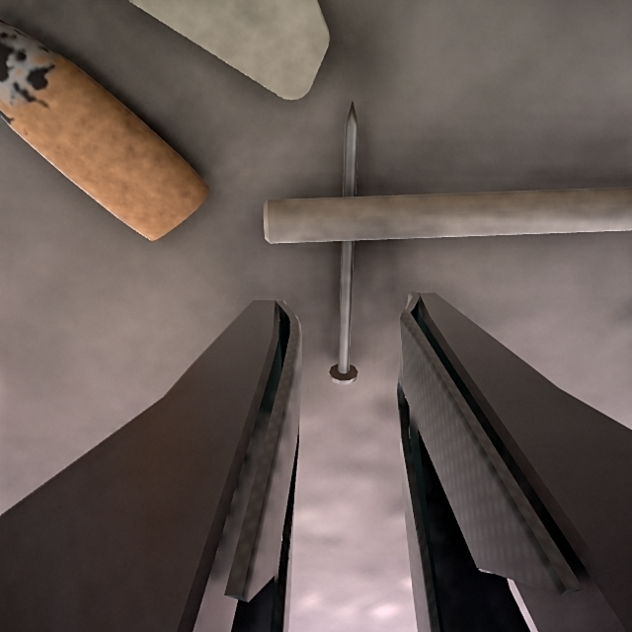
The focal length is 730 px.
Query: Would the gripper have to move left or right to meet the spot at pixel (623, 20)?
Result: Right
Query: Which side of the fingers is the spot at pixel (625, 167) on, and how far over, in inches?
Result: Right: 1.3 inches
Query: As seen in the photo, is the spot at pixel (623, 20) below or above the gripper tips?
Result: Above
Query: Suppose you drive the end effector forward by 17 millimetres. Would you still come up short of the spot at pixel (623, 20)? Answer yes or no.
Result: No
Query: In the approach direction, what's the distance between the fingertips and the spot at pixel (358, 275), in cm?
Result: Roughly 0.7 centimetres
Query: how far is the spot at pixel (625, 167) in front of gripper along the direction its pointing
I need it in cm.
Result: Roughly 0.7 centimetres
